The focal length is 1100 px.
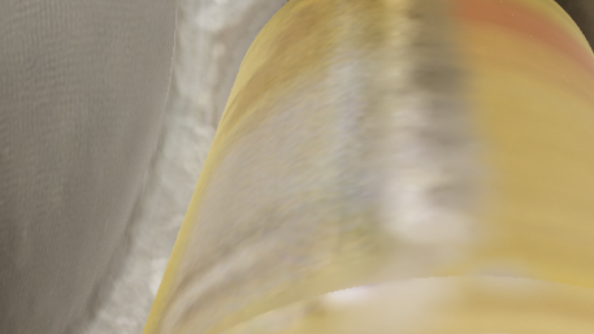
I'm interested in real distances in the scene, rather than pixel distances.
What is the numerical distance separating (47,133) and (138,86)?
0.186 feet

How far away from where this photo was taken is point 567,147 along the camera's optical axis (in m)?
0.141

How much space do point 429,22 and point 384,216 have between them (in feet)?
0.183

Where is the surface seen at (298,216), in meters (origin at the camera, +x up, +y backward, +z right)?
(-0.006, -0.130, 0.000)

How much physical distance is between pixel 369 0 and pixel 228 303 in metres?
0.076

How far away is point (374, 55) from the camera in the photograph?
163 millimetres

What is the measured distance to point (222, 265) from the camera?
0.432ft

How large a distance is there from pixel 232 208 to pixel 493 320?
5.0 centimetres

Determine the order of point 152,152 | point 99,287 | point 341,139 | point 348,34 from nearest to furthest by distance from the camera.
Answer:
point 341,139, point 348,34, point 152,152, point 99,287

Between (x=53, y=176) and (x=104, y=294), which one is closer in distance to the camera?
(x=104, y=294)

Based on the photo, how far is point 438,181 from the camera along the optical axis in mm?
128

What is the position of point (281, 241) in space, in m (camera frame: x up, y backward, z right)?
(-0.009, -0.127, -0.002)

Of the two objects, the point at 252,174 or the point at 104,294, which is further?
the point at 104,294

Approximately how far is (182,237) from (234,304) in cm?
3.8

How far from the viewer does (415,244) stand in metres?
0.117

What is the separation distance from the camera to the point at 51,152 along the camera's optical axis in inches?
13.23

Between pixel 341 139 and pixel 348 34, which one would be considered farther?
pixel 348 34

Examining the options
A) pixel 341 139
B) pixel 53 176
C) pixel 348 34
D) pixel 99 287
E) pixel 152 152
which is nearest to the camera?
pixel 341 139

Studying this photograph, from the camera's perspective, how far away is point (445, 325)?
10.3 centimetres

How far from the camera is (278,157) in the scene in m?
0.147

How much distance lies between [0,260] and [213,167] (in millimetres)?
192

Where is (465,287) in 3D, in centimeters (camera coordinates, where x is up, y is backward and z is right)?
(-1.2, -10.7, 1.7)

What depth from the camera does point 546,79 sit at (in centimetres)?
16.0
